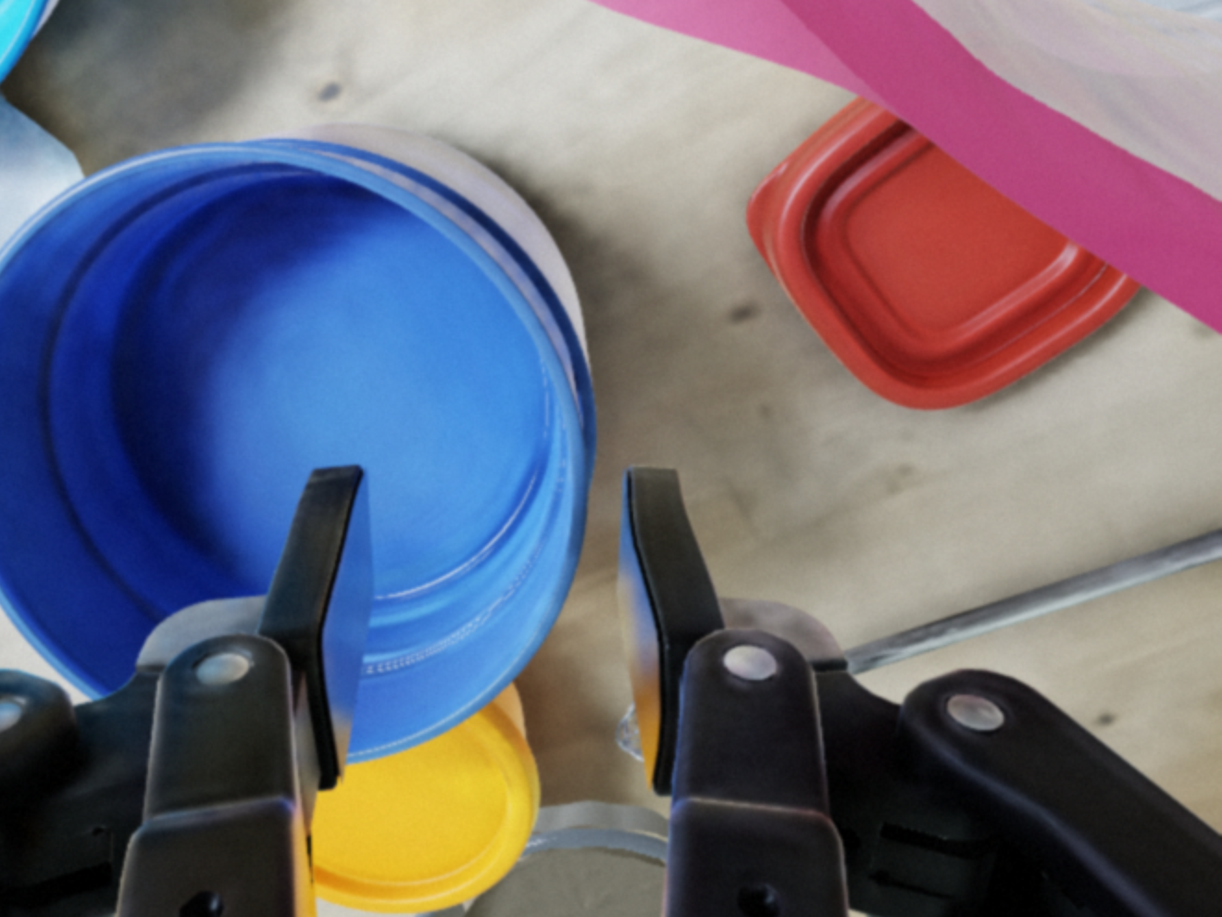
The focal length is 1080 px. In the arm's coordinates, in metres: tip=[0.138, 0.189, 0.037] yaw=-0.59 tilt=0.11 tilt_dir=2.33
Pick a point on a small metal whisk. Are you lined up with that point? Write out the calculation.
Small metal whisk: pixel (928, 632)
Where the gripper would land: (538, 345)
Offset right in the picture ≈ 0.092 m
Offset up in the picture ≈ -0.080 m
Picture right, in the arm's axes = (cos(yaw), sin(yaw)) = (cos(-0.59), sin(-0.59)) = (0.831, -0.556)
Picture up, in the arm's axes = (-sin(yaw), cos(yaw)) = (0.556, 0.831)
Move = offset right · picture right + offset up · picture up = 0.092 · (0.831, -0.556) + (-0.080) · (0.556, 0.831) = (0.032, -0.118) m
New position = tip + move = (0.138, 0.189) + (0.032, -0.118) = (0.170, 0.071) m
Length of the move = √(0.032² + (-0.118)²) = 0.122 m
Lined up (within 0.02 m)? 0.122 ≥ 0.02, so no
